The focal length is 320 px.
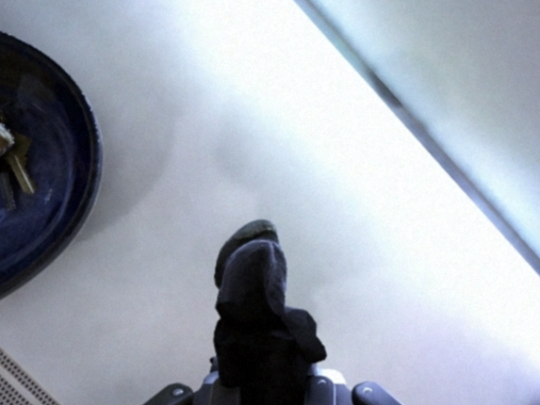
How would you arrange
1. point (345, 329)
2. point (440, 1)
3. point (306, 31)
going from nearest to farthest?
point (440, 1) < point (345, 329) < point (306, 31)

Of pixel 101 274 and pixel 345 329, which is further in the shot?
pixel 345 329

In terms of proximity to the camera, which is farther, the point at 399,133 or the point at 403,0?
the point at 399,133

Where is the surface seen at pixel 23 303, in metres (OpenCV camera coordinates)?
(-0.175, 0.070, 0.251)

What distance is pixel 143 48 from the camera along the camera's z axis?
12.14 inches

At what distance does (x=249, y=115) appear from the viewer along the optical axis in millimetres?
333

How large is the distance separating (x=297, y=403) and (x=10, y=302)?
22.3cm

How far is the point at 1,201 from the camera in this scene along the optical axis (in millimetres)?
246

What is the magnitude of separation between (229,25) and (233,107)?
3.95 inches

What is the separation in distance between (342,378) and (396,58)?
0.280m

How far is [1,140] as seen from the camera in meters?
0.236

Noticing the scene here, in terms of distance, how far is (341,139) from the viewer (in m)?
0.365

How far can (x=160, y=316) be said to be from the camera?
10.92 inches

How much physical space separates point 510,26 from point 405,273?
25.3 cm

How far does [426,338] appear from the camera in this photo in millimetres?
355

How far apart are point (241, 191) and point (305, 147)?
0.290 ft

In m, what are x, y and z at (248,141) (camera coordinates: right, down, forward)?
(-0.021, -0.065, 0.328)

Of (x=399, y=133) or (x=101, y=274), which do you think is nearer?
(x=101, y=274)

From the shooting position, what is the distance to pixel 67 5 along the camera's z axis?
0.292 meters

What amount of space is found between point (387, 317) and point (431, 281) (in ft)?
0.242

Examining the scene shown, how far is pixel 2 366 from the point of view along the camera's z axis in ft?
1.237

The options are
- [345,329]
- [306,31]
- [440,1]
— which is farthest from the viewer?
[306,31]

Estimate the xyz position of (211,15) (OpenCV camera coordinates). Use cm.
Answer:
(-6.4, -20.7, 33.9)
